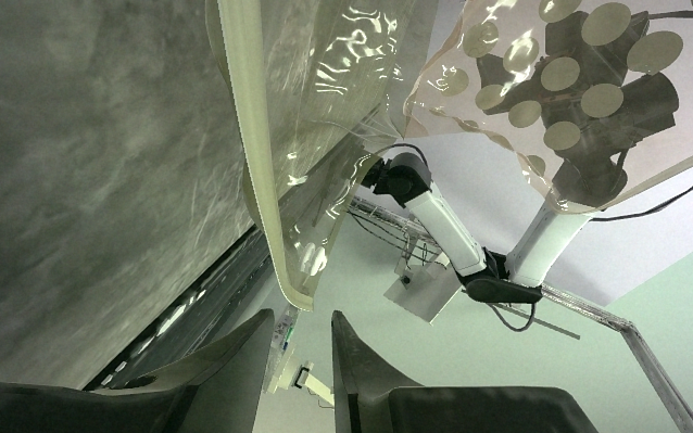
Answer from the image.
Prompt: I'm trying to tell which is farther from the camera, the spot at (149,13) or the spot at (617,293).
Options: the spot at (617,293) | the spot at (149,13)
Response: the spot at (617,293)

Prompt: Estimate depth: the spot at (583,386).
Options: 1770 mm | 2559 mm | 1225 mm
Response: 1225 mm

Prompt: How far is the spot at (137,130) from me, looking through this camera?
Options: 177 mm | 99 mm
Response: 99 mm

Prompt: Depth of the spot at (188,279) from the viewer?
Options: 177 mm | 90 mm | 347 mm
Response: 177 mm

